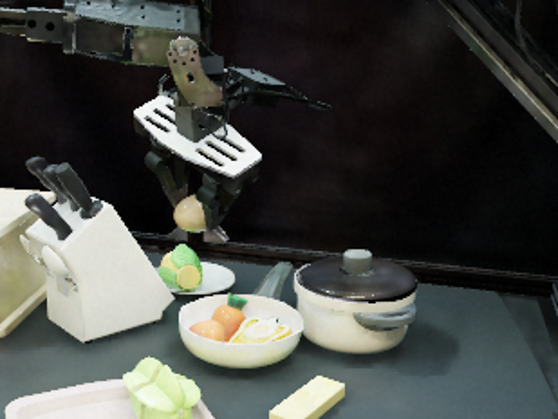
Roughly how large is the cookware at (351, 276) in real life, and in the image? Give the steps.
Real span ≈ 11.1 cm
Opposite edges: (298, 276), (414, 276)
Span in the image = 414 − 298 = 116 px
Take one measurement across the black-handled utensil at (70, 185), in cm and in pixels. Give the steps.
Real span ≈ 5.7 cm
Opposite edges: (56, 169), (95, 214)
Span in the image = √((95 − 56)² + (214 − 169)²) = 60 px
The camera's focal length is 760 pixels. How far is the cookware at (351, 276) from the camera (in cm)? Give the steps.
Depth = focal length × real span / span in the image = 760 × 11.1 / 116 = 72.7 cm
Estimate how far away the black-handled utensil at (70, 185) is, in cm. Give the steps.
Depth = focal length × real span / span in the image = 760 × 5.7 / 60 = 72.2 cm
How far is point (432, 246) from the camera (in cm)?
91.2
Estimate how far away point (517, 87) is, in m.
0.481
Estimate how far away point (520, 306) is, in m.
0.844
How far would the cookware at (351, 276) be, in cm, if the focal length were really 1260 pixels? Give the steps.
Depth = focal length × real span / span in the image = 1260 × 11.1 / 116 = 120.6 cm
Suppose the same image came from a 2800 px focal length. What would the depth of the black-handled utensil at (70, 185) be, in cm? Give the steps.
Depth = focal length × real span / span in the image = 2800 × 5.7 / 60 = 266.0 cm
